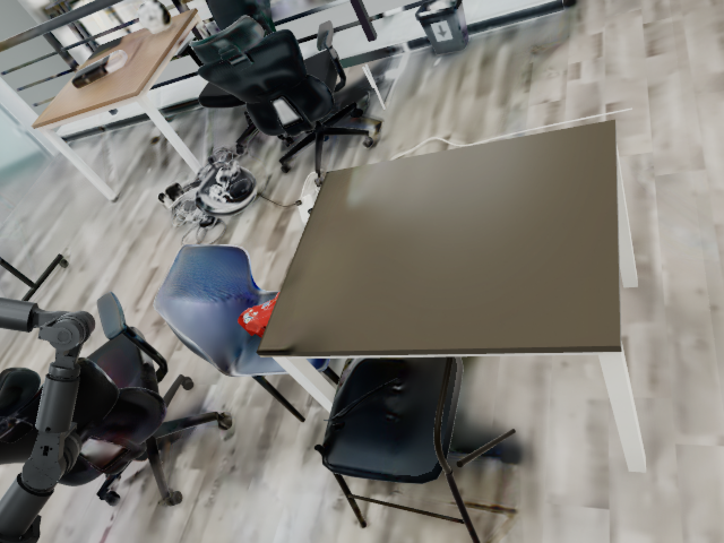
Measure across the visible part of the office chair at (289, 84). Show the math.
True span ≈ 60.6 cm
Edges: (251, 119), (333, 47)
Span in pixels = √((333 - 251)² + (119 - 47)²) = 109 px
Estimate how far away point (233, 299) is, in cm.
234.4
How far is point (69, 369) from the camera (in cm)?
134.8
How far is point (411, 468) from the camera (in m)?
1.718
